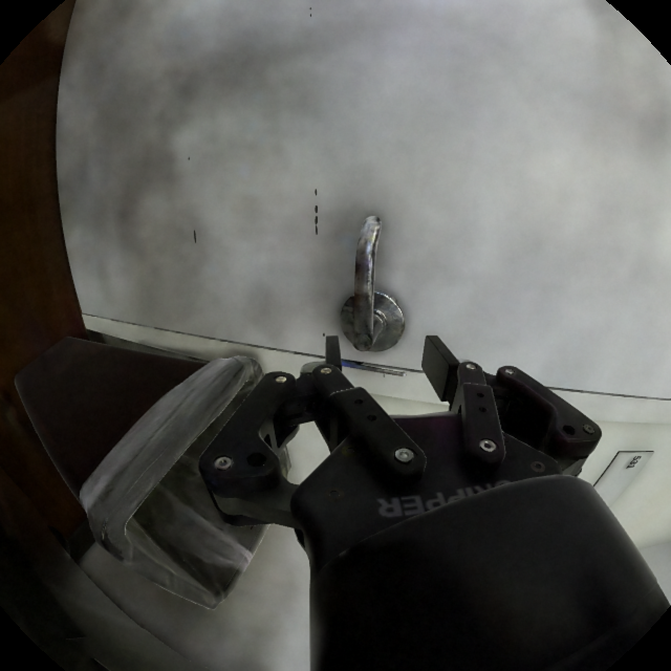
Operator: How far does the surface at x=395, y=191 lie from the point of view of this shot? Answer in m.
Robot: 0.313 m
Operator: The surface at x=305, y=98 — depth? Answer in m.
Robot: 0.287 m
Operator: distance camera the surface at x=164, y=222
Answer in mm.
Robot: 436 mm
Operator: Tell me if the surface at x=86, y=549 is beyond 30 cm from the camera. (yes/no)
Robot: yes
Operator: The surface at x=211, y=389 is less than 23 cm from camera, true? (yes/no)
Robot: no
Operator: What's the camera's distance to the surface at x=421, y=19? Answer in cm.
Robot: 19.5 cm
